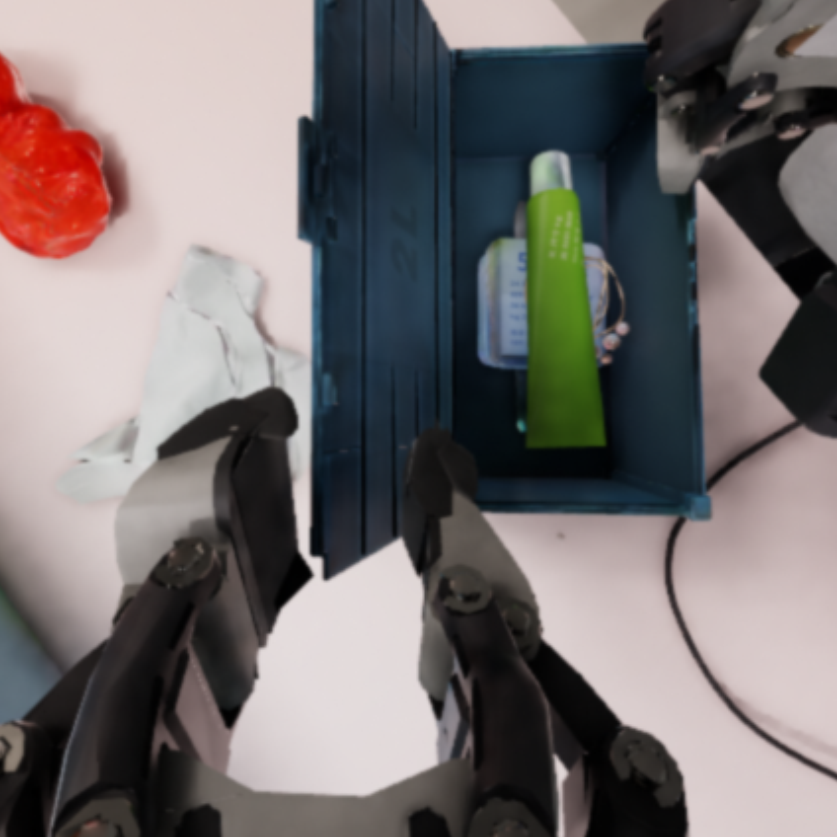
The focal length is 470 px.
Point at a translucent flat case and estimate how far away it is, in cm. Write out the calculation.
Pixel: (500, 312)
Edges: (502, 239), (502, 367)
Span in pixels = 367 - 239 = 128 px
Actual span ~ 7.0 cm
Depth = focal length * actual span / span in pixels = 470 * 7.0 / 128 = 25.7 cm
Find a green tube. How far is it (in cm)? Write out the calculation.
Pixel: (553, 352)
Edges: (564, 187), (566, 446)
Span in pixels = sqrt((566 - 564)**2 + (446 - 187)**2) = 259 px
Actual span ~ 13.4 cm
Depth = focal length * actual span / span in pixels = 470 * 13.4 / 259 = 24.3 cm
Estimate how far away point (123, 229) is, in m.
0.308
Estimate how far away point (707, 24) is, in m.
0.133
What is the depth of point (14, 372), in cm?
30.7
